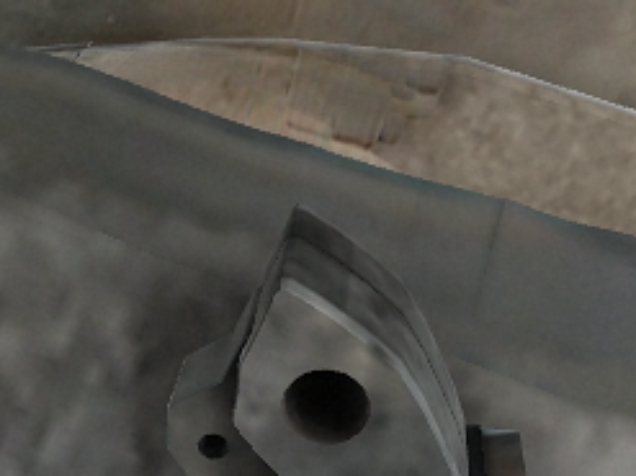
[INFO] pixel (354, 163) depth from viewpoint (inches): 6.2
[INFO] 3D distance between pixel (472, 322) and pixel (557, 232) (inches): 1.0
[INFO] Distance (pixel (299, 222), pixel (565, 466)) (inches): 1.8
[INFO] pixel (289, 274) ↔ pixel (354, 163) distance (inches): 2.1
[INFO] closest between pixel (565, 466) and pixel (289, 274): pixel (289, 274)
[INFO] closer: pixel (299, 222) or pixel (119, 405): pixel (299, 222)
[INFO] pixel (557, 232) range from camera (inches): 6.2
